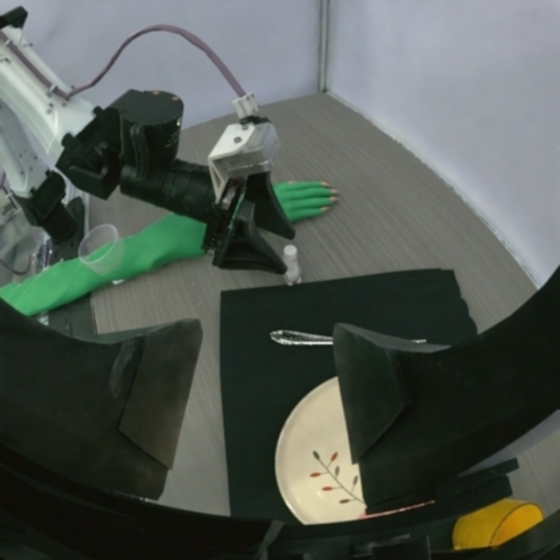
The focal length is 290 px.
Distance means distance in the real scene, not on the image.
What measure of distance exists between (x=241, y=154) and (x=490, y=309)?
420 mm

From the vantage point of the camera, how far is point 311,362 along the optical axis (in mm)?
339

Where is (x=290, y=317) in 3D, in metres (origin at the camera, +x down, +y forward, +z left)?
(0.049, 0.371, -0.014)

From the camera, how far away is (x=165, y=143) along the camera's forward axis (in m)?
0.211

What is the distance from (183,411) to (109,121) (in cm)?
23.9

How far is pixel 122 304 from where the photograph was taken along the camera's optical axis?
1.292 ft

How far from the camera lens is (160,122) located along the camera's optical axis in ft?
0.619

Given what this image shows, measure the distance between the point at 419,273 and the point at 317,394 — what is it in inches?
9.32

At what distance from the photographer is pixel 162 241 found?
1.302 ft

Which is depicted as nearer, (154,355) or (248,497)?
(154,355)

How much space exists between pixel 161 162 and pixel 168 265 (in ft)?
0.737

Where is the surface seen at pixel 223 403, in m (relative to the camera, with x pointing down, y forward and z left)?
(0.149, 0.317, 0.068)

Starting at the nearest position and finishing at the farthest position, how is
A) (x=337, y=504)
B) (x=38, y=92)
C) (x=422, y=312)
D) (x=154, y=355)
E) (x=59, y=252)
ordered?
(x=154, y=355), (x=38, y=92), (x=337, y=504), (x=422, y=312), (x=59, y=252)

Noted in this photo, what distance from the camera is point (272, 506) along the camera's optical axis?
25.2 centimetres

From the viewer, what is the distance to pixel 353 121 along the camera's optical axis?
62.8 centimetres

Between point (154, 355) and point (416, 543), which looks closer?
point (416, 543)

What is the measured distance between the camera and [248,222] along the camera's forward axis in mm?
239
